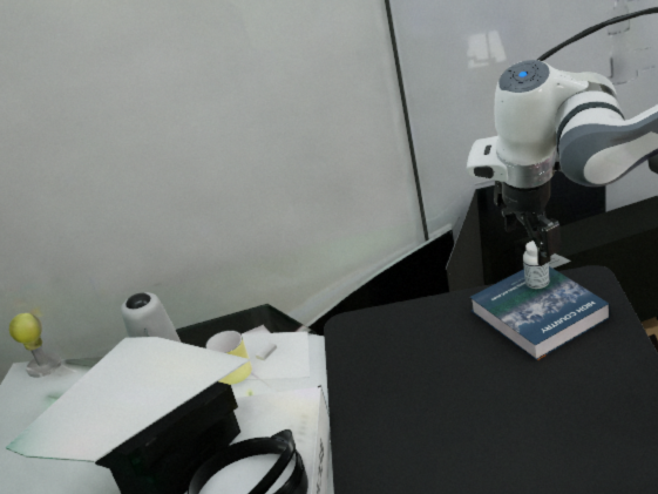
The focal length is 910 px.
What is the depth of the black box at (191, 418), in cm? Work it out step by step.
Real span ≈ 23.6 cm
Endpoints: (115, 470), (233, 391)
Span in pixels = √((233 - 115)² + (470 - 391)²) = 142 px
Depth = focal length · real span / span in pixels = 910 · 23.6 / 142 = 151.2 cm
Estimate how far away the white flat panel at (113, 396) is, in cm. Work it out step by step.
Real span ≈ 34.8 cm
Endpoints: (24, 456), (193, 345)
Span in pixels = √((193 - 24)² + (456 - 345)²) = 202 px
Depth = focal length · real span / span in pixels = 910 · 34.8 / 202 = 156.8 cm
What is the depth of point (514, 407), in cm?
182.0
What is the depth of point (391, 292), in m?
2.770
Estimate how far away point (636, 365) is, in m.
1.878
